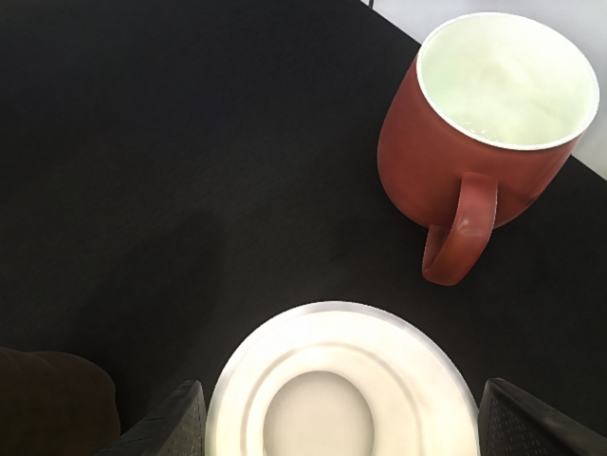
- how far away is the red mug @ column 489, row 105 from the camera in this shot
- 25.6 centimetres
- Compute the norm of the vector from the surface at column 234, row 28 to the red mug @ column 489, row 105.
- 19.6 centimetres
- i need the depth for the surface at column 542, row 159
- 17.5 centimetres
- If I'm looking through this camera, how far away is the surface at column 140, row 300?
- 23.1 centimetres
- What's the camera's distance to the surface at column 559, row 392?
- 21.1 centimetres
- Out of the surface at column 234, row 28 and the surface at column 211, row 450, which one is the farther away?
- the surface at column 234, row 28
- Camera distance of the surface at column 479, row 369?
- 21.6 centimetres
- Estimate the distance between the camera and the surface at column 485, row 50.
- 22.4 centimetres
